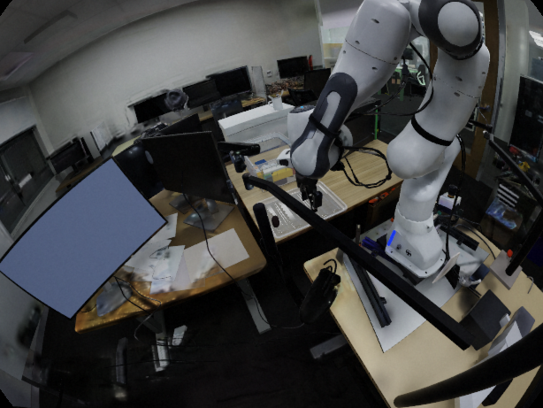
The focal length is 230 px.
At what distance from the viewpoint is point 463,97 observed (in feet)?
0.911

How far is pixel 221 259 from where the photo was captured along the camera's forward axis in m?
0.965

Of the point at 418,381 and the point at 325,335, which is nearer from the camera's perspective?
the point at 418,381

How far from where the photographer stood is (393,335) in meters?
0.466

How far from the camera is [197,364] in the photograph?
119.6 centimetres

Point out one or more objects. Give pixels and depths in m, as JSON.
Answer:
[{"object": "monitor", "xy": [189, 146], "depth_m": 0.860}, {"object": "black box", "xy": [484, 316], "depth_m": 0.347}]

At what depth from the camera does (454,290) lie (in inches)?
19.59

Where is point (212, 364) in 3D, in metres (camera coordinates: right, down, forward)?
(-0.384, 1.047, 1.193)

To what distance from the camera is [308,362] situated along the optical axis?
3.718 ft

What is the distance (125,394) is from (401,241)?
6.396ft

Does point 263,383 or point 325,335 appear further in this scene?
point 325,335

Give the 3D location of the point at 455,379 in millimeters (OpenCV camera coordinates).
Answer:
(235, 224, 157)

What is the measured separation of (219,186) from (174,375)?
4.336 feet

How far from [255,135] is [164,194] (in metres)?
0.791

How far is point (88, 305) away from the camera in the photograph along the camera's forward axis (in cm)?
81.9

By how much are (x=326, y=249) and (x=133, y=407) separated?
6.438ft

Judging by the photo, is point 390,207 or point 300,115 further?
point 390,207

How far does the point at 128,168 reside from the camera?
1090 mm
